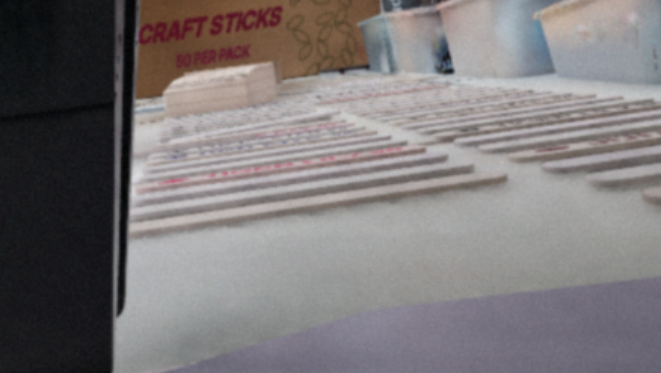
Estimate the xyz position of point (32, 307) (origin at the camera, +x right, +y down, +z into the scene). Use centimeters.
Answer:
(-3.1, 1.3, 6.2)

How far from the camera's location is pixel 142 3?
97.2cm

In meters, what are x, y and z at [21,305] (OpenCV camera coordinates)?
(-0.032, 0.013, 0.062)

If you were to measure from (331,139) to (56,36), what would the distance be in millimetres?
248

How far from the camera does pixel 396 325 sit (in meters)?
0.076

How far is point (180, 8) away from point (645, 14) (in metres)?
0.780

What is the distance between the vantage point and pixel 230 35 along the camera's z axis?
3.354ft

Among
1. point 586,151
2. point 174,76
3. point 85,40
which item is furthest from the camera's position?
point 174,76

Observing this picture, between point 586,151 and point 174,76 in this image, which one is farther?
point 174,76

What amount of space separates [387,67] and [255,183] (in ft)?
2.221

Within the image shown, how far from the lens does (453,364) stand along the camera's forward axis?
0.066 meters

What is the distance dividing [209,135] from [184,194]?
0.161 meters

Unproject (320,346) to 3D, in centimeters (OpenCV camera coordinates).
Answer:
(-0.1, 1.8, 7.2)

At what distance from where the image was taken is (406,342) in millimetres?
72

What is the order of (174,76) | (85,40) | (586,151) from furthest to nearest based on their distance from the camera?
(174,76)
(586,151)
(85,40)

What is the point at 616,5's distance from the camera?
15.13 inches

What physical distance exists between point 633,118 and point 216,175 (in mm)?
163

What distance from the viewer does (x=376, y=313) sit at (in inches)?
3.13

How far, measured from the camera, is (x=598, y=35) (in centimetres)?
41.4

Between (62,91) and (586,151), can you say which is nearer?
(62,91)

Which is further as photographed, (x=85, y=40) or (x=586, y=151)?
(x=586, y=151)

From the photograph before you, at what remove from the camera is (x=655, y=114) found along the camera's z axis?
26.3 cm
